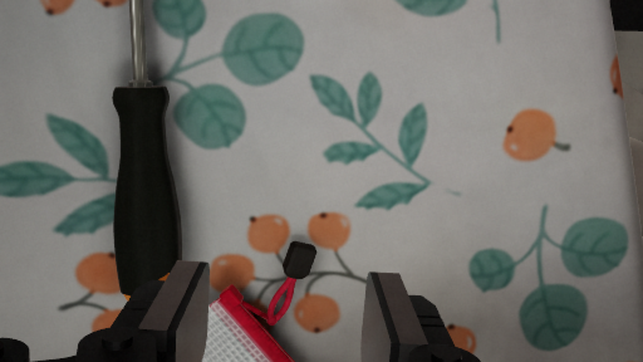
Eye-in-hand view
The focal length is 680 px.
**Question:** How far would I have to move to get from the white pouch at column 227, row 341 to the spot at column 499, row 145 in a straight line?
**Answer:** 15.5 cm.

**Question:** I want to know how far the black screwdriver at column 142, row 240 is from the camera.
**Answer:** 28.7 cm.

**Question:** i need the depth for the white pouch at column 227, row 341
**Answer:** 31.8 cm.

